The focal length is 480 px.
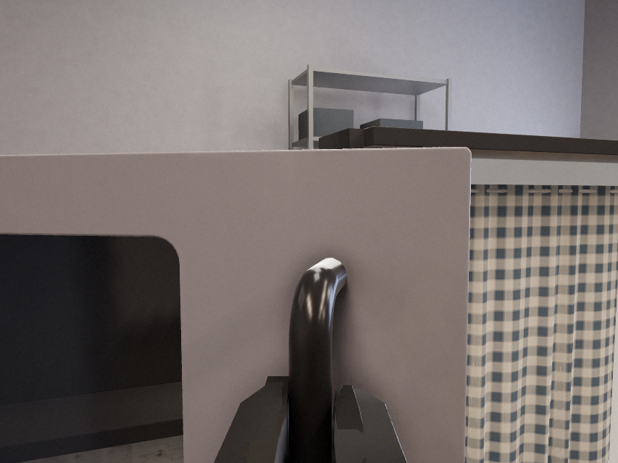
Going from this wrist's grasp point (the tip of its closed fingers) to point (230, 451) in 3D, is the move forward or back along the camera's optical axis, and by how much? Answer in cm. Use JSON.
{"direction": "back", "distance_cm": 2.3}

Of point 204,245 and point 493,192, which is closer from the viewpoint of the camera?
point 204,245

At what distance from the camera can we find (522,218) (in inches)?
15.99

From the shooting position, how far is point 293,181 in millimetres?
134

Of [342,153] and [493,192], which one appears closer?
[342,153]

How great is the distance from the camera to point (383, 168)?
129 millimetres

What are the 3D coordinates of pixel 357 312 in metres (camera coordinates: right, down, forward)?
(0.013, 0.022, 0.133)

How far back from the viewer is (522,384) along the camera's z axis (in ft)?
1.384

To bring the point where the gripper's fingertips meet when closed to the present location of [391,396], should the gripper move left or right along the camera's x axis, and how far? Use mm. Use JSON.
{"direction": "right", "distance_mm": 22}

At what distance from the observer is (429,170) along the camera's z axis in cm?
12.6

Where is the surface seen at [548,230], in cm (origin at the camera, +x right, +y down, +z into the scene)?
(21.0, -0.1, 41.7)

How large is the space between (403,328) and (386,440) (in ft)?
0.123

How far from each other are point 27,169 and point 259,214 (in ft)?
0.246

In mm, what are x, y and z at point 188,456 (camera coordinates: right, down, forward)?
(-36, 68, 147)

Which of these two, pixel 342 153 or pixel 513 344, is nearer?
pixel 342 153

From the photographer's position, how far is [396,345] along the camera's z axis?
5.16 inches

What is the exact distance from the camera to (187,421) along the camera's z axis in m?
0.146

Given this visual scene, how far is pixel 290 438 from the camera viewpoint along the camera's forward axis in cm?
10.9

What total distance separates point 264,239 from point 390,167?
0.132ft

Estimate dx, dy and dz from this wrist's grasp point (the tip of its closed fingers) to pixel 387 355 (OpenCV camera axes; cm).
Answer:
(2.1, -1.0, 1.4)

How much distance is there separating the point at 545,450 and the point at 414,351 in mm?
387

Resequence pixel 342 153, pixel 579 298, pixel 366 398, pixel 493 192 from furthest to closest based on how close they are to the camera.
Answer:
pixel 579 298 → pixel 493 192 → pixel 342 153 → pixel 366 398

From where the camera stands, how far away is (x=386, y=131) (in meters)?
0.307

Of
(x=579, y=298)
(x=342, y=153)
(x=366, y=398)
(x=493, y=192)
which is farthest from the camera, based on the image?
(x=579, y=298)

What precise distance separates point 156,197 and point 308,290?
0.060 meters

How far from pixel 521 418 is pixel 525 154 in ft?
0.768

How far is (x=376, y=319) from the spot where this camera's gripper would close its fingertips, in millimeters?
30
